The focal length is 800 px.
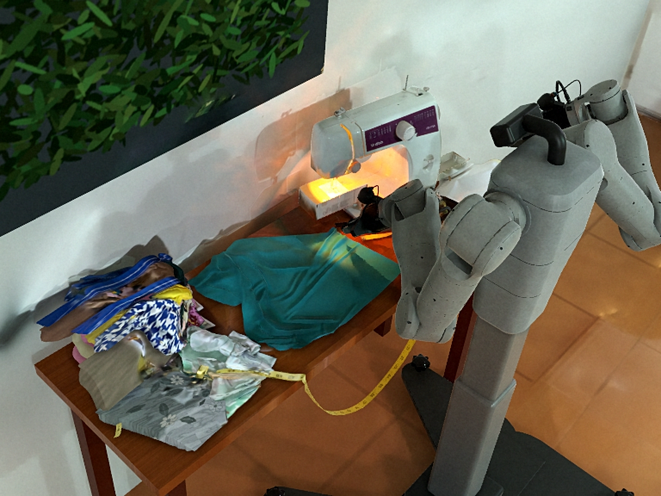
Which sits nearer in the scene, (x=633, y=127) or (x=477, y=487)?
(x=633, y=127)

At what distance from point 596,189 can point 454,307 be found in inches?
14.30

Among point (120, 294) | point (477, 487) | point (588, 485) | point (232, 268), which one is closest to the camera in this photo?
point (120, 294)

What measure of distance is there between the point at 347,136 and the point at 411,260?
0.383 m

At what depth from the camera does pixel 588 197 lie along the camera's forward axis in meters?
1.545

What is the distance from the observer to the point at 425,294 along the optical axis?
1593 millimetres

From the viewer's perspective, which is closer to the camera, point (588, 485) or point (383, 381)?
point (383, 381)

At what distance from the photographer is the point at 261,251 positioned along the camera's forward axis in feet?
6.694

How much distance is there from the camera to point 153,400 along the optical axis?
1.634 meters

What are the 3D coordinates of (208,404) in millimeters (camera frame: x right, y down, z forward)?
(-252, 323, 1647)

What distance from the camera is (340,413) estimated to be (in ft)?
6.517

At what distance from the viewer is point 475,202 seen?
145.2 centimetres

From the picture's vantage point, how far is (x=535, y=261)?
155.6 centimetres

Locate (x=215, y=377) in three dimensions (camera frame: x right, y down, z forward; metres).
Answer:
(-0.245, 0.276, 1.695)

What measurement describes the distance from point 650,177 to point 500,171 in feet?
1.750

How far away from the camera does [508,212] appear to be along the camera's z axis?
148.1cm

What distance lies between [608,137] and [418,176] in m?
0.584
